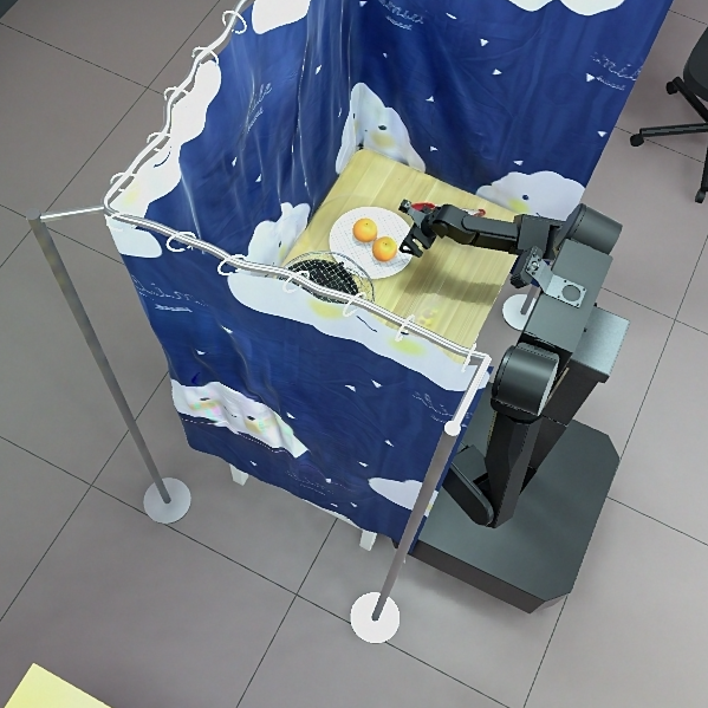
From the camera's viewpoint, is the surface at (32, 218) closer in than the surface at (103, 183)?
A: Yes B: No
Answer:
A
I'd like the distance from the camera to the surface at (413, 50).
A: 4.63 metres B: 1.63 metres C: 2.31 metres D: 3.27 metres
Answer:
C
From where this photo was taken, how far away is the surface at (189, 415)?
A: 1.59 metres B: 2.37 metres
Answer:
B
